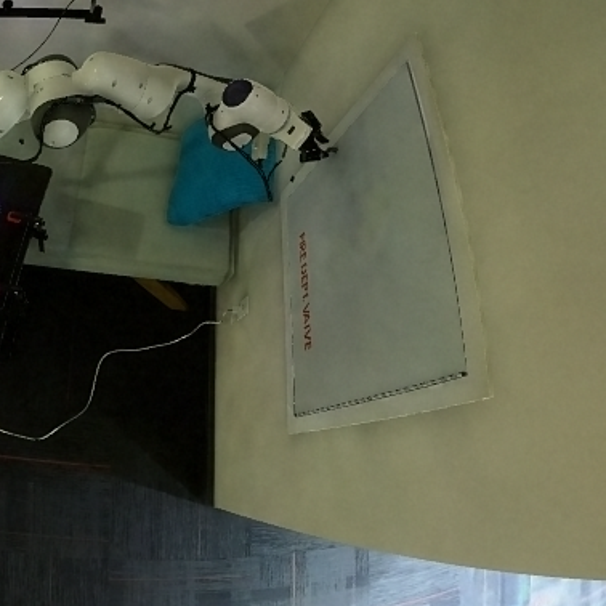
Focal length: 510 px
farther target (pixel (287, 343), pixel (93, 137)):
pixel (93, 137)
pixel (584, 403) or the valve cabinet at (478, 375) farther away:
valve cabinet at (478, 375)
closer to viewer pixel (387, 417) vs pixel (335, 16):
pixel (387, 417)
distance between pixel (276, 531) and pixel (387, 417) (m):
1.4
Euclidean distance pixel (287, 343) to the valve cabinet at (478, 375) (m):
0.7
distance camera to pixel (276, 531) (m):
2.1
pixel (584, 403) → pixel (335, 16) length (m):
1.3
